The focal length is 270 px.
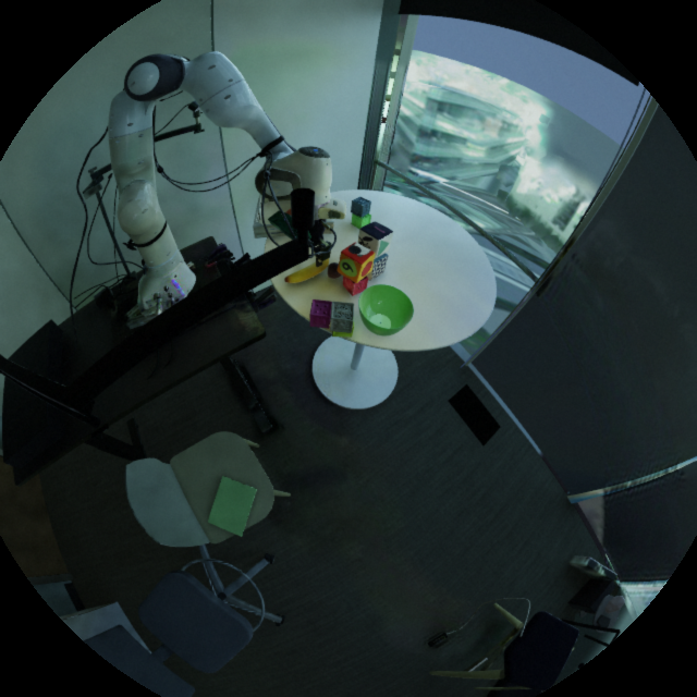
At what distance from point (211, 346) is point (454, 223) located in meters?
1.150

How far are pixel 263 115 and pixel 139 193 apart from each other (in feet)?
1.086

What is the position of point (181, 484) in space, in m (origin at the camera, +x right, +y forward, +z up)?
(-0.788, 1.005, -0.639)

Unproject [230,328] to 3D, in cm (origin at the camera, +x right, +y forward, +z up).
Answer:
(-35.3, 76.0, 6.0)

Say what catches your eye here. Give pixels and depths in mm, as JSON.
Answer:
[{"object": "green rectangular slab", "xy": [227, 503], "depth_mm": 990}, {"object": "green bowl", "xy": [392, 315], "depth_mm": 791}, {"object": "swivel chair", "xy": [206, 614], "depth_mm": 582}, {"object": "multicolored toy cube", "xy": [355, 258], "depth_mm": 717}, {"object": "patterned cube", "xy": [370, 232], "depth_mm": 750}]

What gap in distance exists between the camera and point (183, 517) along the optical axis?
0.856 meters

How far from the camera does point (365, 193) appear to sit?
1.176 m

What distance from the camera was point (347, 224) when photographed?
1017 millimetres

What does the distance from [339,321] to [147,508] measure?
98.7 cm

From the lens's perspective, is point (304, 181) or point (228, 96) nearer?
point (228, 96)

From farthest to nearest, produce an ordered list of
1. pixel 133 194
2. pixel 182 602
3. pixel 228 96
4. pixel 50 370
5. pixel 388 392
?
1. pixel 388 392
2. pixel 182 602
3. pixel 50 370
4. pixel 133 194
5. pixel 228 96

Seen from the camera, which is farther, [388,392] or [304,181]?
[388,392]

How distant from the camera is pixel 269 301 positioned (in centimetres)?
93.0

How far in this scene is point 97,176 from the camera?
0.528 metres

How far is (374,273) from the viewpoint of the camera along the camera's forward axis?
0.848 metres

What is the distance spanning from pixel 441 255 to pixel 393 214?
0.307 m

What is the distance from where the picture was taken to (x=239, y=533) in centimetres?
93.0

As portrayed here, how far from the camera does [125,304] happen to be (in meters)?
0.759
